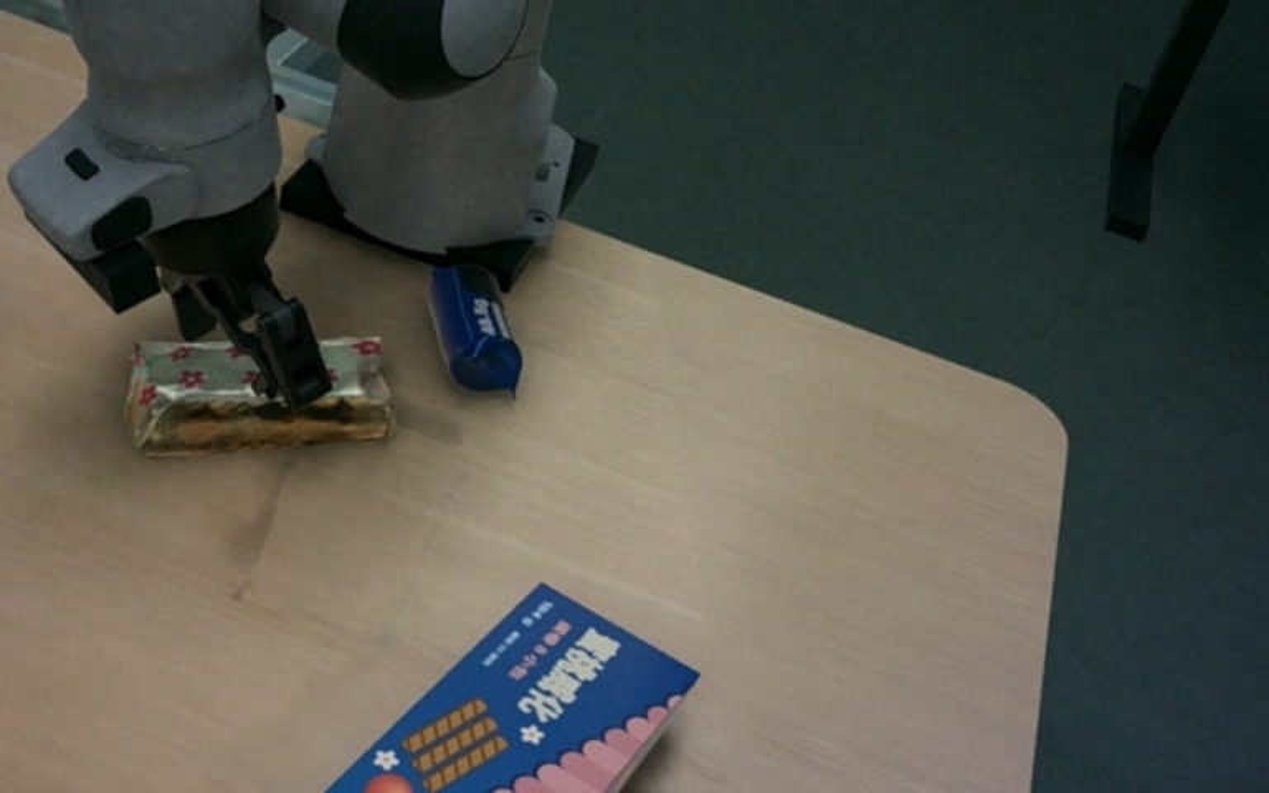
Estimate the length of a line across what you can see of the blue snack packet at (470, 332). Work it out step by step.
Physical span ≈ 4.6 cm
Edges: (439, 344), (508, 320)
Apparent span = √((508 - 439)² + (344 - 320)²) = 73 px
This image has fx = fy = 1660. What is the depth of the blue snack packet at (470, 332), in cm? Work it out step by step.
Distance from the camera = focal length × physical span / apparent span = 1660 × 4.6 / 73 = 104.6 cm
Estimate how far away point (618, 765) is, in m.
0.771
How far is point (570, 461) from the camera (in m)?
1.010
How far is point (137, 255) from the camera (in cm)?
80.3
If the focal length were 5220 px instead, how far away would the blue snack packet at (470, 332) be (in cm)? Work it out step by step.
Distance from the camera = focal length × physical span / apparent span = 5220 × 4.6 / 73 = 328.9 cm
